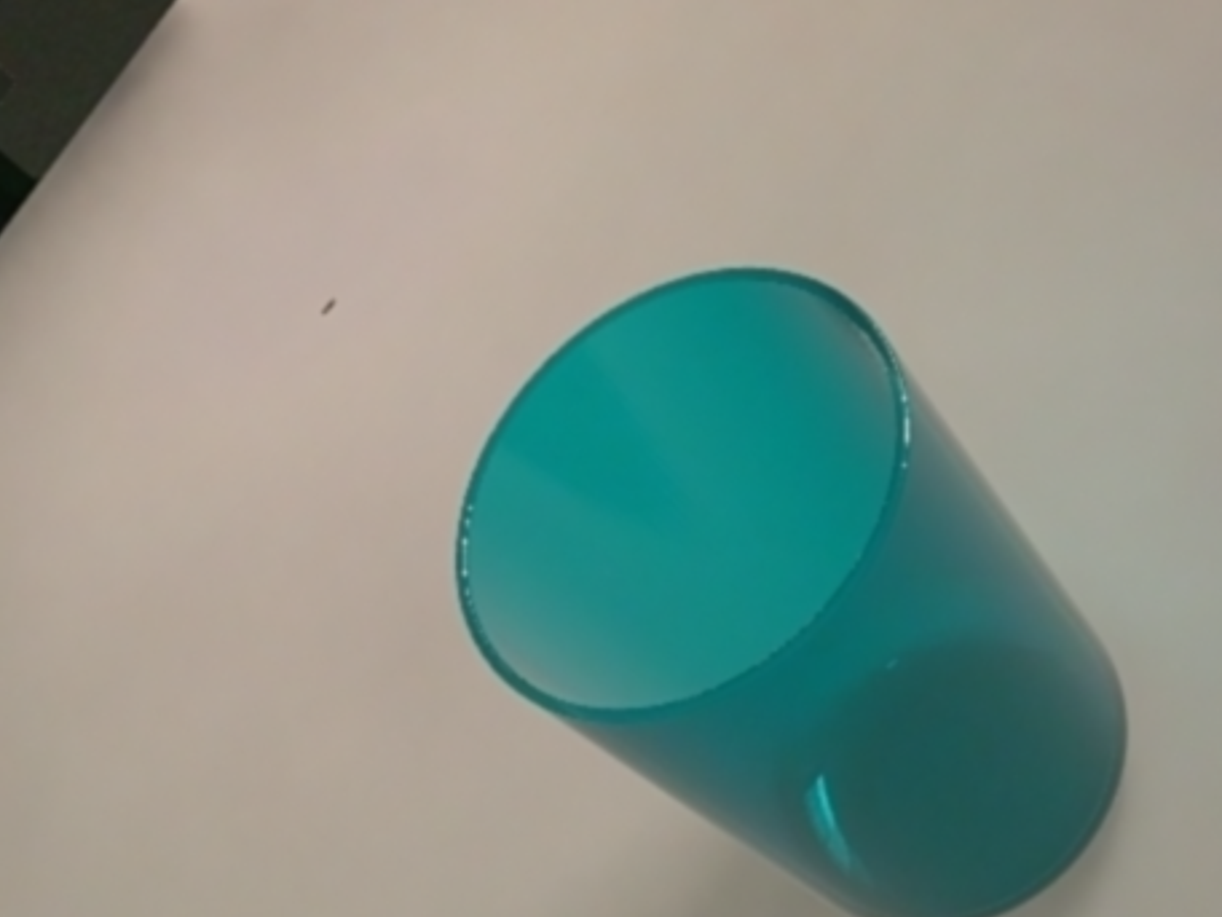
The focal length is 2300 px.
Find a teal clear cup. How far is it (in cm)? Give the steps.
Pixel: (850, 585)
Edge pixels: (609, 756), (991, 483)
Size in pixels = √((991 − 609)² + (756 − 483)²) = 470 px
Physical size ≈ 6.5 cm
Distance from the camera = focal length × physical size / size in pixels = 2300 × 6.5 / 470 = 31.8 cm
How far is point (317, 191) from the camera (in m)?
0.561
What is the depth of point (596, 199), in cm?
50.3
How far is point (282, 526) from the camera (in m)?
0.510
